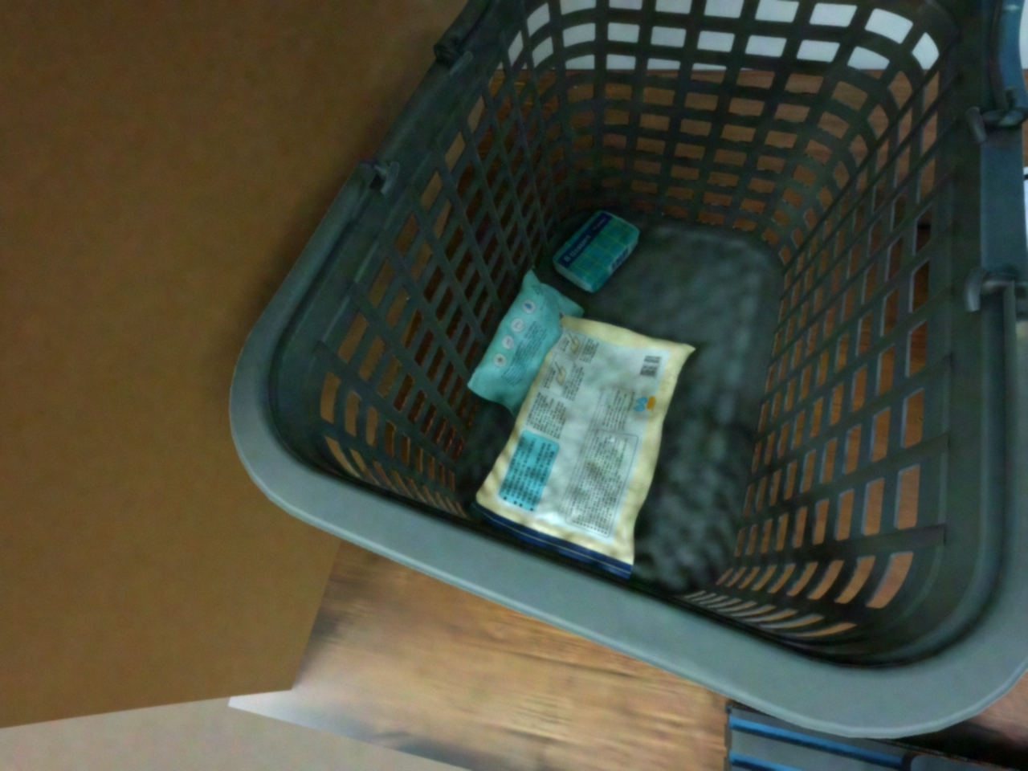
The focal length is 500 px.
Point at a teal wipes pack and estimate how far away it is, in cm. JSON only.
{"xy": [526, 315], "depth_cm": 43.3}
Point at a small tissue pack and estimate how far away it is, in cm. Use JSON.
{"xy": [592, 251], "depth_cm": 50.2}
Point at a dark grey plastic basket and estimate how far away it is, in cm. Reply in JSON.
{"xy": [975, 384], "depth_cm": 18.6}
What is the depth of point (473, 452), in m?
0.448
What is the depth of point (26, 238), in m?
0.199
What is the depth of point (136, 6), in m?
0.228
